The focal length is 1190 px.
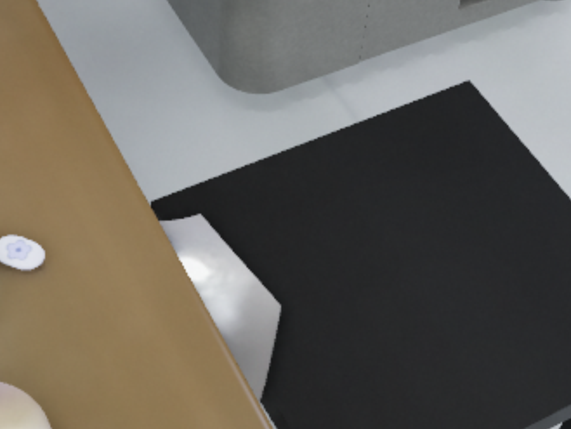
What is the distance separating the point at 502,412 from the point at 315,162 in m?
0.225

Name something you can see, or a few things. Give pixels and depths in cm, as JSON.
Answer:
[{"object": "low stool", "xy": [516, 308], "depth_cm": 77.9}]

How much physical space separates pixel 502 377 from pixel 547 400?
3.1 cm

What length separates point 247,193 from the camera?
0.822m

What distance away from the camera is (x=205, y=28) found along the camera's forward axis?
1.292 metres

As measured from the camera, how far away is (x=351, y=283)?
2.565 feet

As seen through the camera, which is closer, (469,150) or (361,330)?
(361,330)

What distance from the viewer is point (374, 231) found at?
2.656 feet

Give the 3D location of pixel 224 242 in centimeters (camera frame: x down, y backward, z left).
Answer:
(1.8, -78.1, 4.0)

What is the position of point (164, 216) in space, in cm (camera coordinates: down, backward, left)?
(0.1, -80.5, 8.2)

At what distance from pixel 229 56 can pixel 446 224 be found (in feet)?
1.675

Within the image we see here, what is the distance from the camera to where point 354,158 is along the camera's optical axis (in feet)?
2.783

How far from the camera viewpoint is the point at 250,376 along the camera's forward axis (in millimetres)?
721

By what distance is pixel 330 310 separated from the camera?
2.520ft

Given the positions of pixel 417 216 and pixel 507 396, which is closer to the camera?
pixel 507 396

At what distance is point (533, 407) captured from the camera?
28.91 inches

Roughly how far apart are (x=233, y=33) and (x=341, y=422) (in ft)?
2.012

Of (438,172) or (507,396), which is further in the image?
(438,172)
